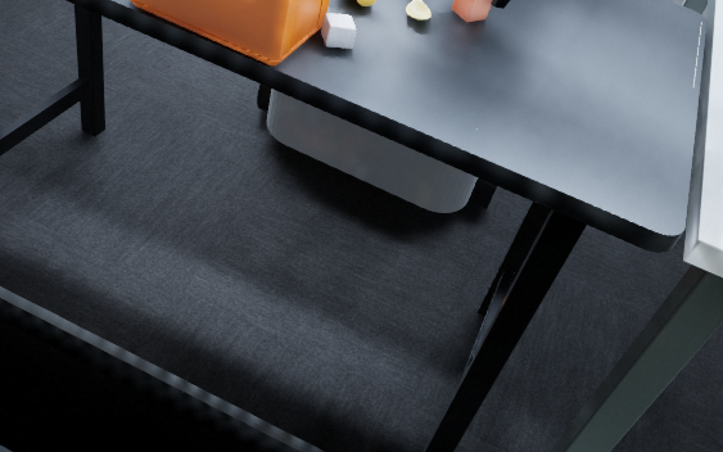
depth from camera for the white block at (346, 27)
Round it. The z-distance from the camera to the white block at (346, 27) is 0.8 m.
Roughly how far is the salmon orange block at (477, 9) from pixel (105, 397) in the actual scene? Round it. The distance separating the salmon orange block at (477, 9) and pixel (105, 397) is roughly 0.9 m.
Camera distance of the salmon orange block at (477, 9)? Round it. Along the camera's viewing axis, the salmon orange block at (477, 9) is 1.0 m out.
